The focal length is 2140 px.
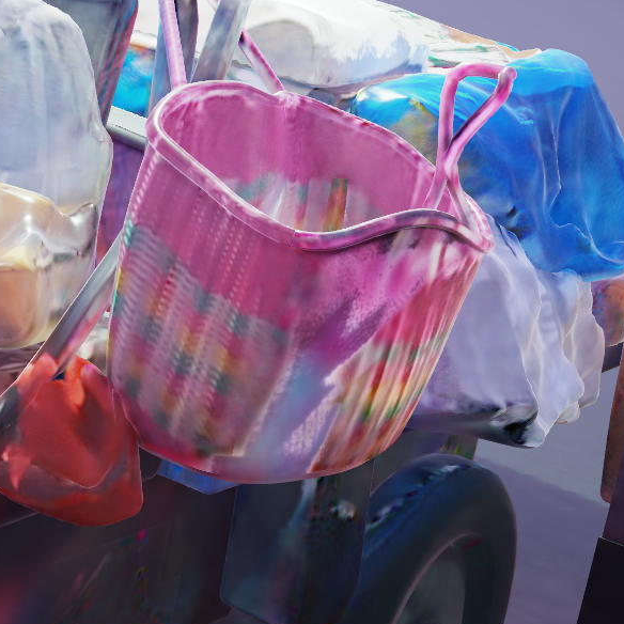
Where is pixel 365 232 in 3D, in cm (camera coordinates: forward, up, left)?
(174.4, 6.5, -4.4)

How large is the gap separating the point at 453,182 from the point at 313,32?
0.298 m

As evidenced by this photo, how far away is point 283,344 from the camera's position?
5.721 ft

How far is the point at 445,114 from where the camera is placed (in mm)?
1786

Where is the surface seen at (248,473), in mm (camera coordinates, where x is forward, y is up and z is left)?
(1787, -135, 53)

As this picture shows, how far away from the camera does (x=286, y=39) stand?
2.051 m

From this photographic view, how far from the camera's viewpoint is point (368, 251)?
1.759m

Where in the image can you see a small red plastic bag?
(49, 473)

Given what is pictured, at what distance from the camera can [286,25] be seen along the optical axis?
204.9 centimetres

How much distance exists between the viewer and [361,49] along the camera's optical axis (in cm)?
211.4

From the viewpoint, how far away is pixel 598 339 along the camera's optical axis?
8.097ft

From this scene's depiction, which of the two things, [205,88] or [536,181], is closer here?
[205,88]

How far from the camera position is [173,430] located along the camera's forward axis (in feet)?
5.804

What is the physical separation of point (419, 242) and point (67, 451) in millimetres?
345

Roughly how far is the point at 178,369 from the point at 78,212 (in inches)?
9.21

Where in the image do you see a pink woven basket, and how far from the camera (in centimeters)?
(245, 276), 173.3 centimeters

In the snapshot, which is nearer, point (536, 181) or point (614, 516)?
point (614, 516)

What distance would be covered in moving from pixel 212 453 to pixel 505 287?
497 millimetres

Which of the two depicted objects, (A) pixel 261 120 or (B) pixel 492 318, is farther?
(B) pixel 492 318
